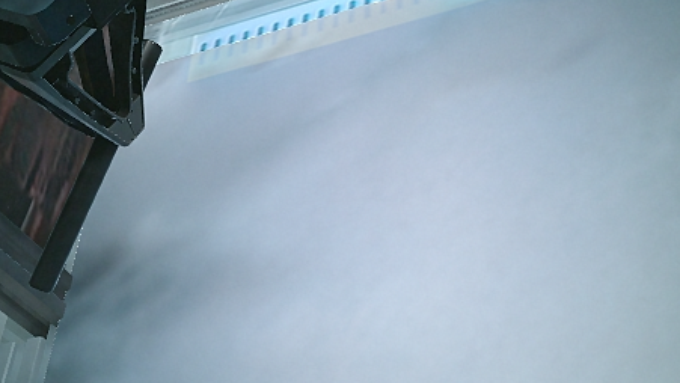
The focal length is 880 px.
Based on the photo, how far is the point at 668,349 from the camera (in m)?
0.364

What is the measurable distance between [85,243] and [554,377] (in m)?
0.298

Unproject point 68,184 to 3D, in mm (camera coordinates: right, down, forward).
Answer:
(-173, -4, 556)

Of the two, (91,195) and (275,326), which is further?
(275,326)

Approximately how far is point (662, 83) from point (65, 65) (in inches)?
11.49

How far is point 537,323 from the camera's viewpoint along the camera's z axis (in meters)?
0.393

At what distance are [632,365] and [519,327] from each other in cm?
5.1

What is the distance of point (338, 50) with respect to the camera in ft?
1.821

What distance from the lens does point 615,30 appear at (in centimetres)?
47.9

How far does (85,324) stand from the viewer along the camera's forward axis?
494 mm

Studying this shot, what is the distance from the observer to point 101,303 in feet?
1.638

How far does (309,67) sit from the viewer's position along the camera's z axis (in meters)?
0.556

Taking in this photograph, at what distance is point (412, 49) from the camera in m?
0.531

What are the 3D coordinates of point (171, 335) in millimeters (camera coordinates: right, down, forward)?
(-90, 77, 466)

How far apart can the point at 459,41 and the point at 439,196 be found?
113mm

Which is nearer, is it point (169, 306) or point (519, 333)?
point (519, 333)

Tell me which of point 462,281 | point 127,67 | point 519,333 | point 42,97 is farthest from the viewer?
point 462,281
